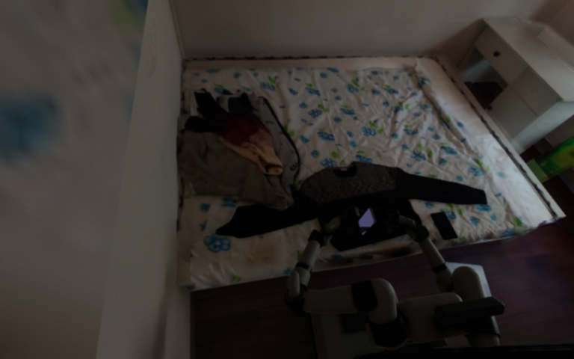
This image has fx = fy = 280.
3D dist the grey garment at column 285, row 194 to the black phone at column 447, row 226 ... 0.85 m
deeper of the spot at pixel column 425, row 235 and the black phone at column 447, row 226 ... the black phone at column 447, row 226
depth at the grey garment at column 285, row 194 ... 1.39 m
measured distance the spot at pixel column 369, row 190 to the spot at pixel column 425, row 235 ... 0.38 m
viewer distance to the spot at pixel column 257, row 135 ... 1.52 m
the spot at pixel column 340, row 327 / the spot at pixel column 235, row 161 distance ... 0.97 m
greater camera distance (the spot at pixel column 228, row 233, the spot at pixel column 355, row 196) ... the spot at pixel column 355, row 196
the spot at pixel column 235, row 161 z-depth ... 1.42 m
